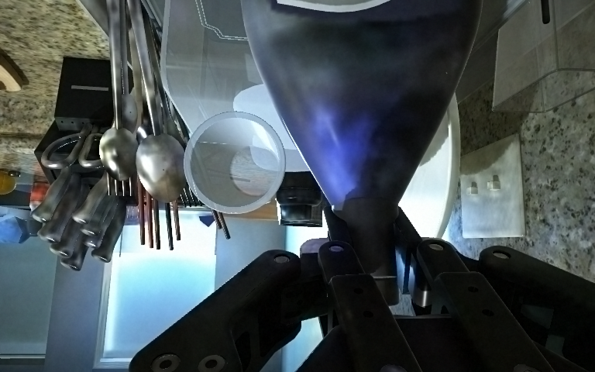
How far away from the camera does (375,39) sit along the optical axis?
0.480 ft

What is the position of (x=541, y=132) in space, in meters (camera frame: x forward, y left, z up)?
(0.387, -0.250, 0.054)

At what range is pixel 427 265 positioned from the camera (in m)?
0.12

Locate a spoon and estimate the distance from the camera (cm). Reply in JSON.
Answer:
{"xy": [108, 146], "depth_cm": 33.3}

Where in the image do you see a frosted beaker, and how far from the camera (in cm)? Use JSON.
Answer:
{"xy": [232, 157], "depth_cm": 37.0}

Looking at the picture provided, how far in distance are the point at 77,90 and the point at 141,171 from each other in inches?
13.34

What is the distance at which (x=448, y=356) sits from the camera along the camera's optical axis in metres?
0.08

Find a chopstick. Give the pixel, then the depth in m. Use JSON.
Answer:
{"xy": [156, 233], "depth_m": 0.440}

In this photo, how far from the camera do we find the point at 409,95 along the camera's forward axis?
0.15 metres

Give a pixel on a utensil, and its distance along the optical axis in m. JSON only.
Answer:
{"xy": [149, 156], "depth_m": 0.336}

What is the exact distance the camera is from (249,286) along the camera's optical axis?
10.5cm

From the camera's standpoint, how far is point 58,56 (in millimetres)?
590

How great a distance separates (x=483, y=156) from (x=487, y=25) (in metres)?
0.19

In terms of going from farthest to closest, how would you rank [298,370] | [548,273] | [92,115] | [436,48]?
[92,115], [436,48], [548,273], [298,370]

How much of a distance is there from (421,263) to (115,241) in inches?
21.60

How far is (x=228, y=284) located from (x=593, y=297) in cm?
9.6

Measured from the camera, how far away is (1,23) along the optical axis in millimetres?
502

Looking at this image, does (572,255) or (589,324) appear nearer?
(589,324)

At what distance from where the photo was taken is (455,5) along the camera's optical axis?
14.8 cm

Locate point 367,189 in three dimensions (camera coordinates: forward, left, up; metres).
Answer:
(0.150, -0.028, -0.001)
